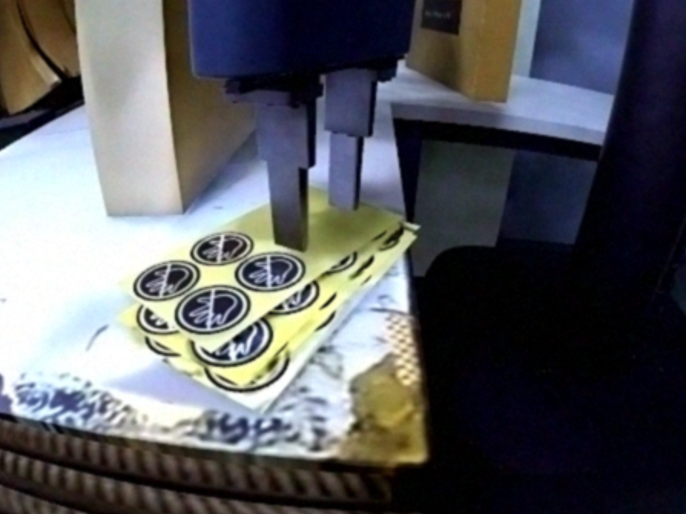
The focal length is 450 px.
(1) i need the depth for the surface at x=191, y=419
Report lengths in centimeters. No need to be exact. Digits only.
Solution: 17
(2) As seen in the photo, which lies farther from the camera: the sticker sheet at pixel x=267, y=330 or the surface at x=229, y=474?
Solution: sticker sheet at pixel x=267, y=330
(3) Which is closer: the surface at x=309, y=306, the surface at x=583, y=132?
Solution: surface at x=309, y=306
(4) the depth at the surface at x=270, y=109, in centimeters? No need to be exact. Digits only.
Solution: 20
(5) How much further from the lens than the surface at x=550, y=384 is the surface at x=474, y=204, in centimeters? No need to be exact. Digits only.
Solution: 81
